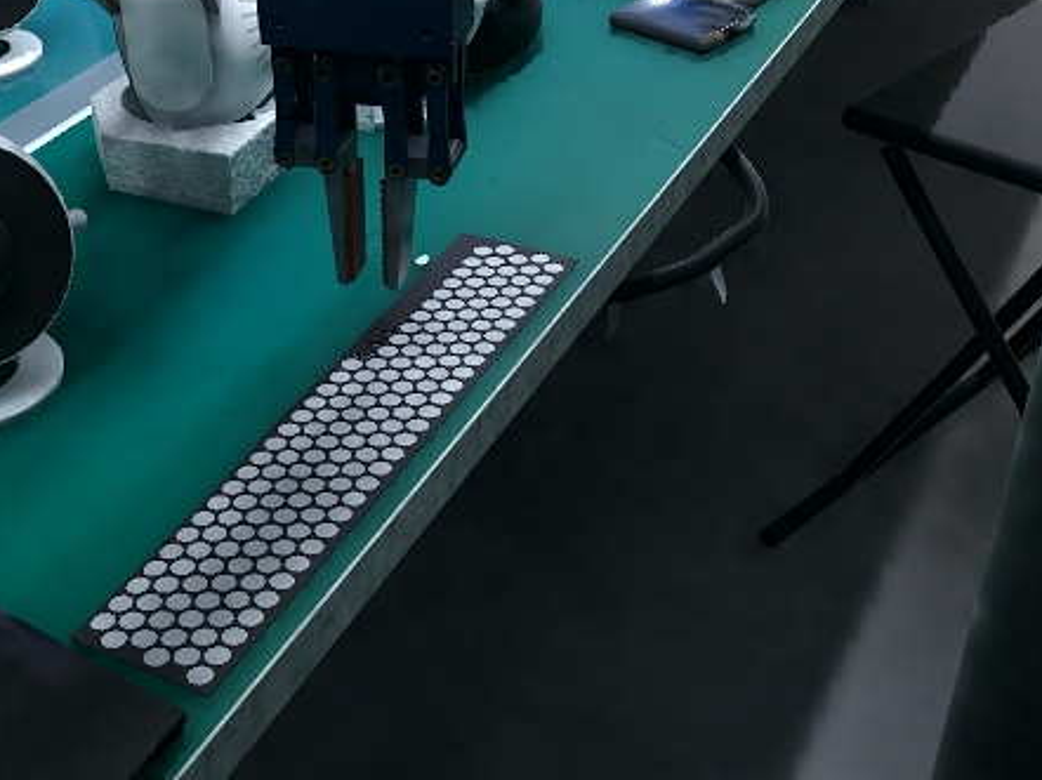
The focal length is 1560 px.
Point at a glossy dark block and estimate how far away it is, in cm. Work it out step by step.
Position in the image: (684, 27)
Opposite edges: (626, 4), (737, 38)
Size in the image = sqrt((737 - 626)^2 + (38 - 4)^2) = 116 px
Physical size: about 7.7 cm
Distance = focal length * physical size / size in the image = 1560 * 7.7 / 116 = 103.6 cm
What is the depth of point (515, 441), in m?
1.857
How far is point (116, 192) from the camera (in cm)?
87.5
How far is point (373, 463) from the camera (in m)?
0.657
